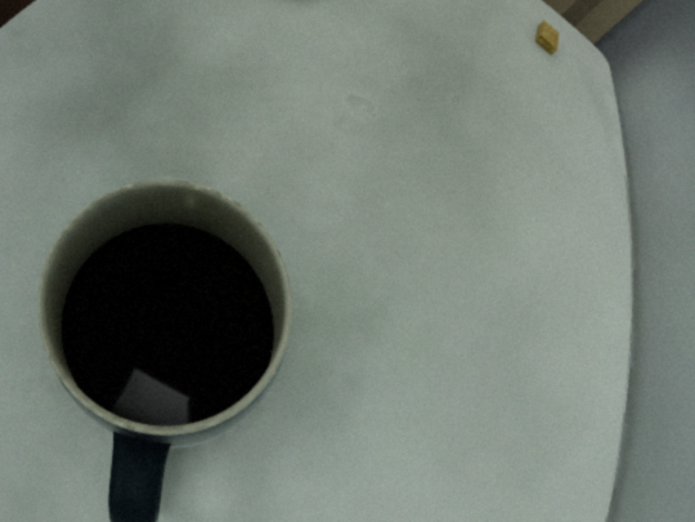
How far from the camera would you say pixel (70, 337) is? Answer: The depth at pixel (70, 337) is 13.1 cm.
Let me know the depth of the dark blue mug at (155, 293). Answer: The dark blue mug at (155, 293) appears at a camera distance of 14.9 cm.
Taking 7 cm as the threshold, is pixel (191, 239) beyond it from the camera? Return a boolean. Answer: true
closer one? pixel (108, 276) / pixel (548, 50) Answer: Of pixel (548, 50) and pixel (108, 276), the one nearer the lens is pixel (108, 276).
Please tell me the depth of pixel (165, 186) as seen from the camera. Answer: Pixel (165, 186) has a depth from the camera of 12.4 cm.
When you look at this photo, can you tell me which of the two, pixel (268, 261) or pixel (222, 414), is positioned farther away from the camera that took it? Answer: From the camera's viewpoint, the farther of pixel (268, 261) and pixel (222, 414) is pixel (268, 261).
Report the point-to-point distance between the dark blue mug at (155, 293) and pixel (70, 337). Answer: Straight-line distance, the dark blue mug at (155, 293) to pixel (70, 337): 3.7 cm.
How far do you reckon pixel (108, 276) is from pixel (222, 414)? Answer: The distance of pixel (108, 276) from pixel (222, 414) is about 7.6 cm.
